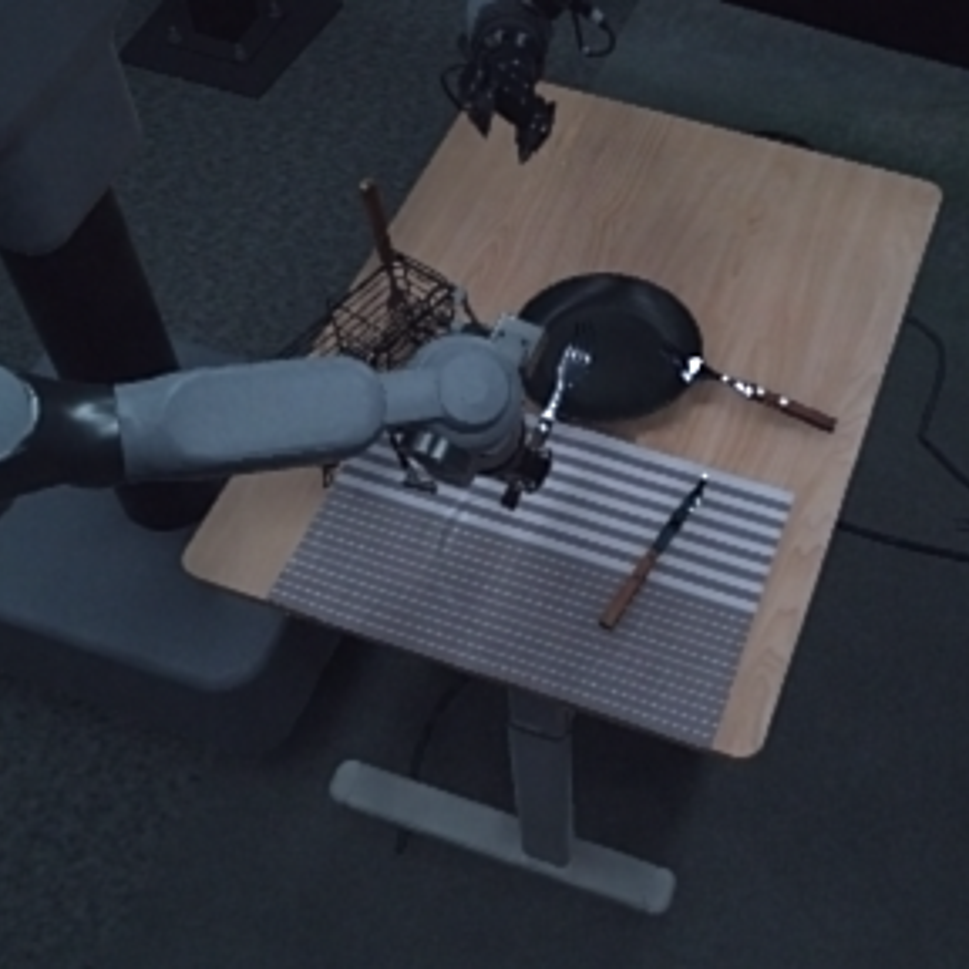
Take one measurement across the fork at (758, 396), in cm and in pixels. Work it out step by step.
True span ~ 20.3 cm
Edges: (660, 351), (834, 431)
Span in pixels = sqrt((834 - 660)**2 + (431 - 351)**2) = 192 px
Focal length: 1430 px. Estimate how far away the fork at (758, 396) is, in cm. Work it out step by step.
Depth = focal length * true span / span in pixels = 1430 * 20.3 / 192 = 151.2 cm
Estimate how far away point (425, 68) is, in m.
2.74
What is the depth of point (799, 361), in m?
1.58
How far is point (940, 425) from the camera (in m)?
2.29
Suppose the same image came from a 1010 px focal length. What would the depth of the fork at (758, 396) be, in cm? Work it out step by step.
Depth = focal length * true span / span in pixels = 1010 * 20.3 / 192 = 106.8 cm
